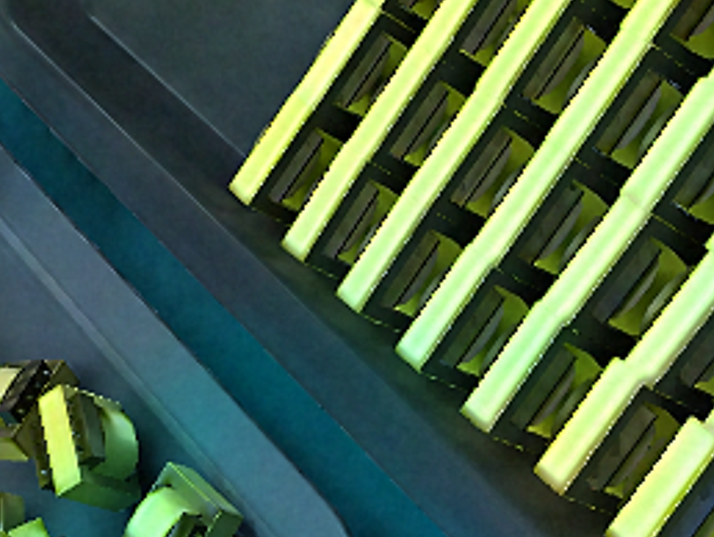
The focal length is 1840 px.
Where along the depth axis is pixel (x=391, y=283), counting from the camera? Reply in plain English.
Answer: It's roughly 37.0 cm from the lens.
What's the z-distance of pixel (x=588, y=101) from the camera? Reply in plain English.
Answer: 35.0 cm or so.
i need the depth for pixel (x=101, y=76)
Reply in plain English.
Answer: 45.4 cm from the camera.
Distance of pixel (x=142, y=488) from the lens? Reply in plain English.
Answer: Approximately 42.3 cm.
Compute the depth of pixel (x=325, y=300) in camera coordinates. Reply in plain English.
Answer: Looks like 38.6 cm.
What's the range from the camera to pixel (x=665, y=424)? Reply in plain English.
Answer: I'd estimate 33.2 cm.
